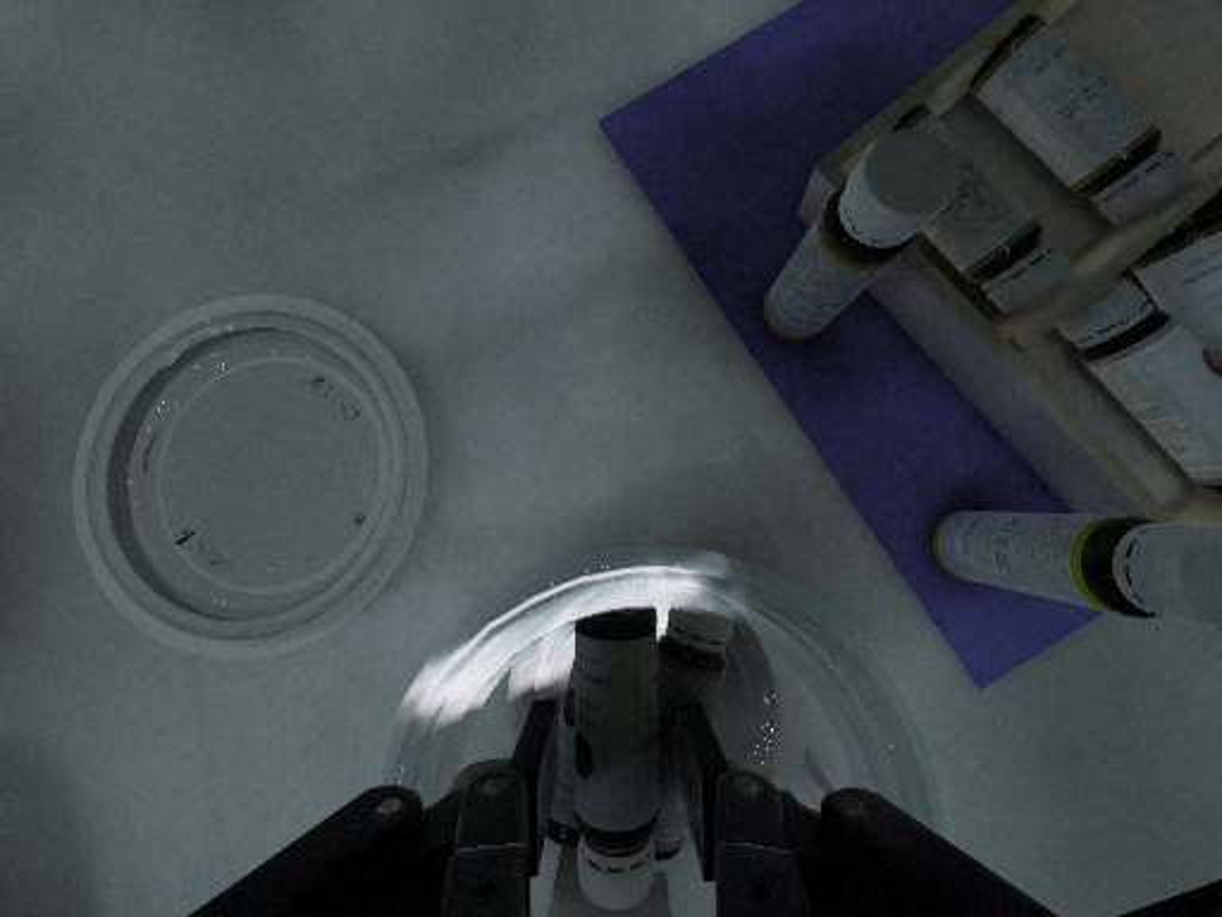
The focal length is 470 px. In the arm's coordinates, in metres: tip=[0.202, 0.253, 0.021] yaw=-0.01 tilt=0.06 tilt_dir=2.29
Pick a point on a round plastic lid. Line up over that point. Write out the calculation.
Round plastic lid: at (318, 440)
Spot straight below the gripper: (615, 713)
Error right in the picture ≈ -0.117 m
Error up in the picture ≈ 0.092 m
Picture right, in the arm's axes = (cos(yaw), sin(yaw)) = (cos(-0.01), sin(-0.01)) = (1.000, -0.010)
Picture up, in the arm's axes = (-sin(yaw), cos(yaw)) = (0.010, 1.000)
Move = error right × picture right + error up × picture up = -0.117 × (1.000, -0.010) + 0.092 × (0.010, 1.000) = (-0.116, 0.093) m
Goal = tip + move = (0.202, 0.253) + (-0.116, 0.093) = (0.086, 0.346) m
Distance to move = √((-0.116)² + 0.093²) = 0.149 m
Lined up before the move (within 0.02 m)? 0.149 ≥ 0.02, so no
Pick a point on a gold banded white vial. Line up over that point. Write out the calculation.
Gold banded white vial: at (1027, 82)
Spot straight below the gripper: (615, 713)
Error right in the picture ≈ 0.147 m
Error up in the picture ≈ 0.214 m
Picture right, in the arm's axes = (cos(yaw), sin(yaw)) = (cos(-0.01), sin(-0.01)) = (1.000, -0.010)
Picture up, in the arm's axes = (-sin(yaw), cos(yaw)) = (0.010, 1.000)
Move = error right × picture right + error up × picture up = 0.147 × (1.000, -0.010) + 0.214 × (0.010, 1.000) = (0.149, 0.213) m
Goal = tip + move = (0.202, 0.253) + (0.149, 0.213) = (0.351, 0.466) m
Distance to move = √(0.149² + 0.213²) = 0.260 m
Lined up before the move (within 0.02 m)? 0.260 ≥ 0.02, so no
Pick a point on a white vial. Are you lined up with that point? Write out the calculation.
White vial: at (1173, 392)
Spot straight below the gripper: (615, 713)
Error right in the picture ≈ 0.182 m
Error up in the picture ≈ 0.102 m
Picture right, in the arm's axes = (cos(yaw), sin(yaw)) = (cos(-0.01), sin(-0.01)) = (1.000, -0.010)
Picture up, in the arm's axes = (-sin(yaw), cos(yaw)) = (0.010, 1.000)
Move = error right × picture right + error up × picture up = 0.182 × (1.000, -0.010) + 0.102 × (0.010, 1.000) = (0.183, 0.100) m
Goal = tip + move = (0.202, 0.253) + (0.183, 0.100) = (0.385, 0.353) m
Distance to move = √(0.183² + 0.100²) = 0.209 m
Lined up (within 0.02 m)? 0.209 ≥ 0.02, so no
